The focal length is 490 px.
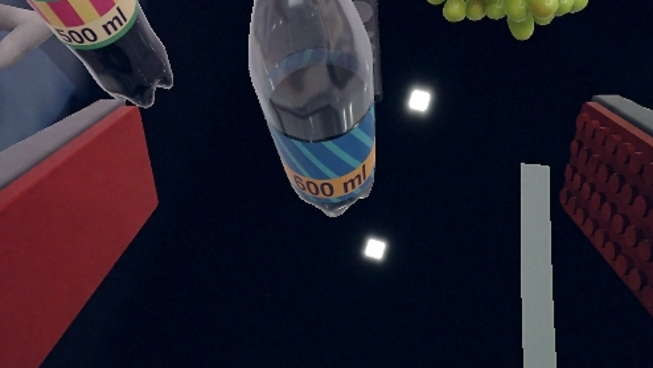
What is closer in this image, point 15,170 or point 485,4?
point 15,170

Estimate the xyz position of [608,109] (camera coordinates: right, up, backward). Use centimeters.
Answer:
(4.9, 1.3, -8.5)

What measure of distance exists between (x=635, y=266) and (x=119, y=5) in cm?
36.1

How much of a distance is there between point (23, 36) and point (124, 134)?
459 mm

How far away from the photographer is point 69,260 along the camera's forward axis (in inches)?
2.76

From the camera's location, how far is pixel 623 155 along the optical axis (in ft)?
0.247

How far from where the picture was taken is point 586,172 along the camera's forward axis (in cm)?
8.9

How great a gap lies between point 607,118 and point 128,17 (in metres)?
0.353

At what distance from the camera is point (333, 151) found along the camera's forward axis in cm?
27.4

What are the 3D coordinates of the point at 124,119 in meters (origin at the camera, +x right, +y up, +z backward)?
(-0.036, 0.011, -0.089)

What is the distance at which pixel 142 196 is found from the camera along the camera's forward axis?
95 mm

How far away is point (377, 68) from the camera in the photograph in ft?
1.365

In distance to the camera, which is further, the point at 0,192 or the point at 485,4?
the point at 485,4

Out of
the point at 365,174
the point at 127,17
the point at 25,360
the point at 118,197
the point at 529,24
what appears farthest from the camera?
the point at 529,24

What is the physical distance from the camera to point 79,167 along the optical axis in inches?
2.90

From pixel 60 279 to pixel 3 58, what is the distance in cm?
48.6

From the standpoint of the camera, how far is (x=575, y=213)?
92 mm

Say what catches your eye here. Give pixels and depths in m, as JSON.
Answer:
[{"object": "blue cap cola bottle", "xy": [327, 93], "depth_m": 0.231}, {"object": "beige figurine", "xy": [23, 23], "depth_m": 0.460}, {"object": "red cap cola bottle", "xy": [132, 49], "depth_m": 0.376}]
